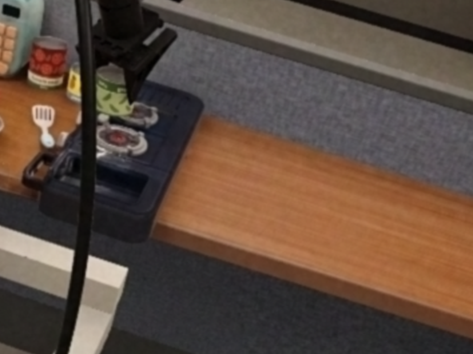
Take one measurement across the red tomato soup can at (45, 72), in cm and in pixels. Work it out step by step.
Real size ≈ 7.1 cm
Endpoints: (43, 89), (49, 50)
Size in pixels = √((49 - 43)² + (89 - 50)²) = 39 px
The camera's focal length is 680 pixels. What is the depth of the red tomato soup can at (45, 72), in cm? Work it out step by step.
Depth = focal length · real size / size in pixels = 680 · 7.1 / 39 = 123.8 cm
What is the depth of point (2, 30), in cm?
113.9
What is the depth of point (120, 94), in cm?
97.2
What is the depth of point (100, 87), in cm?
97.4
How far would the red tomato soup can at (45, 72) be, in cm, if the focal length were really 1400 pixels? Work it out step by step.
Depth = focal length · real size / size in pixels = 1400 · 7.1 / 39 = 254.9 cm
